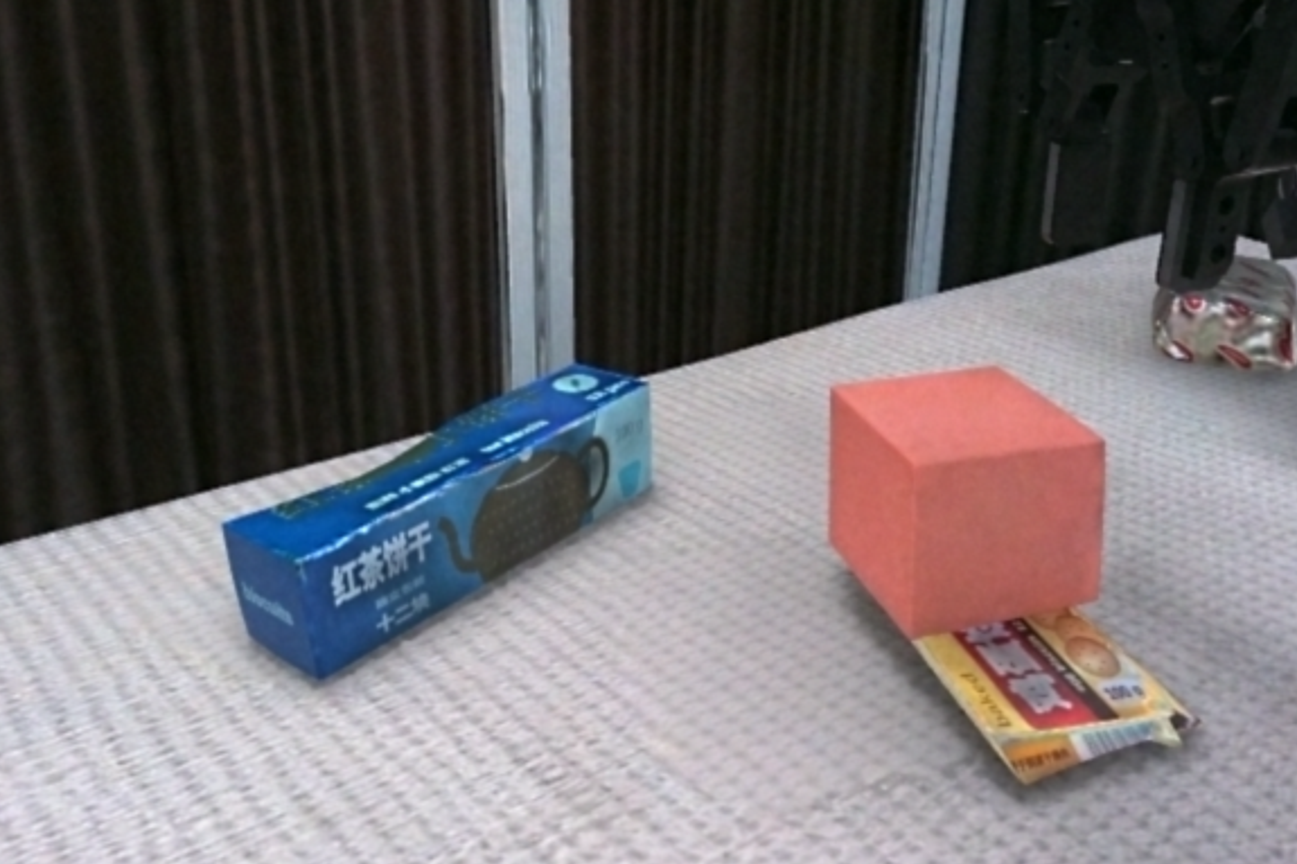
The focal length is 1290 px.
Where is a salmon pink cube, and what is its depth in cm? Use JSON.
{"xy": [912, 497], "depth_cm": 43.7}
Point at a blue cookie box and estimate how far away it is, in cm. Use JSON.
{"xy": [508, 499], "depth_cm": 53.1}
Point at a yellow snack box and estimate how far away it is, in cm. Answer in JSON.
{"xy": [1077, 700], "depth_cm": 43.2}
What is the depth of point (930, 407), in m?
0.474
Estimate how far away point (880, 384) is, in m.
0.494
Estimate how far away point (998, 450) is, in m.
0.441
